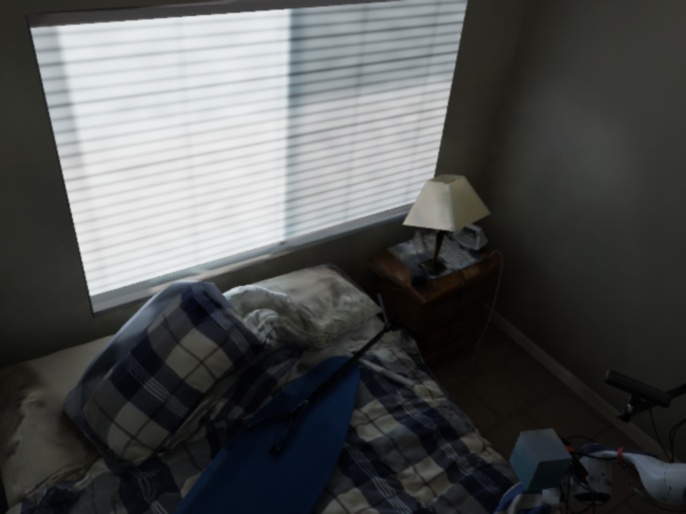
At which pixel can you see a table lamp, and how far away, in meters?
(450, 209), 2.627 meters

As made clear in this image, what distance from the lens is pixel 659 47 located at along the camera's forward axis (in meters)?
2.387

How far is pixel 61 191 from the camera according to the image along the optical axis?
6.610 feet

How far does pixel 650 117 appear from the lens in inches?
98.33

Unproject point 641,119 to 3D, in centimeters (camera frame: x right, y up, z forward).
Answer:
(127.7, 58.9, 253.1)

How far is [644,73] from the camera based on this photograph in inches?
97.09

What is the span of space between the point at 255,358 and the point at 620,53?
198.6cm

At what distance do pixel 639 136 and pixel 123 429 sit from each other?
2.351m

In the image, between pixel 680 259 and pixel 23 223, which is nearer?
pixel 23 223

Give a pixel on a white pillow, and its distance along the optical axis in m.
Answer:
(318, 300), 2.510 m

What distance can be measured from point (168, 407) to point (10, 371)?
2.294ft

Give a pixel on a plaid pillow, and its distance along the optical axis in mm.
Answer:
(131,427), 1884 mm

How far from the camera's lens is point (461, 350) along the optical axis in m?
3.446

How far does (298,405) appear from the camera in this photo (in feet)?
6.873

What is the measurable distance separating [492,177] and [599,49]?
919 millimetres

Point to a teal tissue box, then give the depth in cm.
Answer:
(535, 458), 167.3 cm

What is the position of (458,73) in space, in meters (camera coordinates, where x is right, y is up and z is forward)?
(0.554, 0.883, 2.843)

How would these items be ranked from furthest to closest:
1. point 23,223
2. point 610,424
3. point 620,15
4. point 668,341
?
point 610,424 → point 668,341 → point 620,15 → point 23,223

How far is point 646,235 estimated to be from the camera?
2655mm

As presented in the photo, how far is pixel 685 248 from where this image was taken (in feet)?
8.283

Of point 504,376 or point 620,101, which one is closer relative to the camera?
point 620,101

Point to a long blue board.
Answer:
(315, 441)
